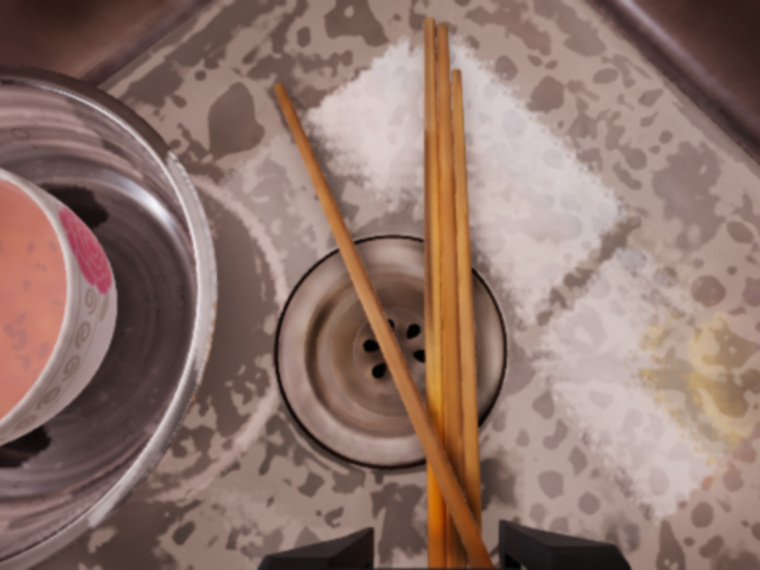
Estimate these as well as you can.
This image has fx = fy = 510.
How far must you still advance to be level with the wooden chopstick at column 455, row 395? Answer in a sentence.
Ignoring sideways offset, the wooden chopstick at column 455, row 395 is ahead of the fingertips along the tool axis by 36 mm.
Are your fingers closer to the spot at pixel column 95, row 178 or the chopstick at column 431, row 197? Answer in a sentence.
Given the spot at pixel column 95, row 178 and the chopstick at column 431, row 197, the closer one to the gripper is the chopstick at column 431, row 197.
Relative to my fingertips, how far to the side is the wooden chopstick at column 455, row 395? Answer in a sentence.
The sideways correction needed to align the end effector with the wooden chopstick at column 455, row 395 is 9 mm to the right.
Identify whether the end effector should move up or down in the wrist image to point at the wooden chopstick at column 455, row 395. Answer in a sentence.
From the wrist cam's viewpoint, getting the tool on the wooden chopstick at column 455, row 395 means going up.
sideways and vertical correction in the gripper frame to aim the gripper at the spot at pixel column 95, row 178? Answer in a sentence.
The alignment correction needed for the spot at pixel column 95, row 178 in the gripper's frame is 171 mm to the left and 154 mm up.
